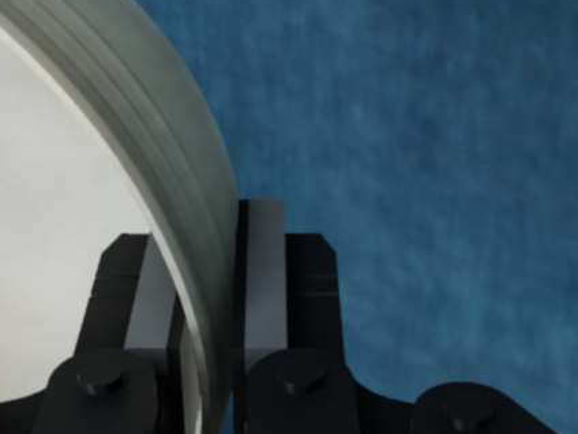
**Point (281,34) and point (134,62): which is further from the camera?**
point (281,34)

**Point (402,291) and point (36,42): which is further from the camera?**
point (402,291)

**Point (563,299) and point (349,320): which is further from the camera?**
point (349,320)

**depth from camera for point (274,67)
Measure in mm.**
333 mm

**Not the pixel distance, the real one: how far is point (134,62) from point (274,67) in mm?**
185 mm

